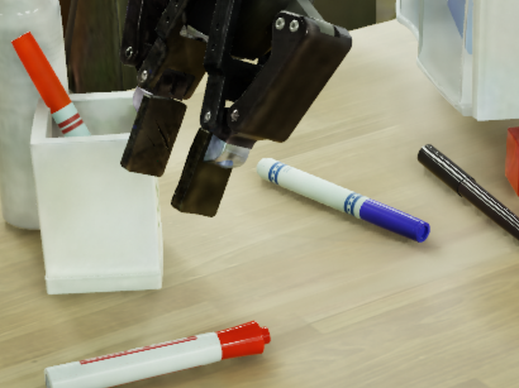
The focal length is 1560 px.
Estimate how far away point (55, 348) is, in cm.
85.4
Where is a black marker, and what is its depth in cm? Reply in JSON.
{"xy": [514, 229], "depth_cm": 91.8}
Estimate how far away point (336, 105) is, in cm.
111.5
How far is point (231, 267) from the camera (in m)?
0.919
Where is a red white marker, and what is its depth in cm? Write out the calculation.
Pixel: (187, 350)
Edges: (45, 385), (220, 343)
Apparent span = √((220 - 45)² + (385 - 343)²) = 180 px
Actual span ≈ 9.5 cm
Distance = focal length × actual span / apparent span = 1560 × 9.5 / 180 = 82.3 cm
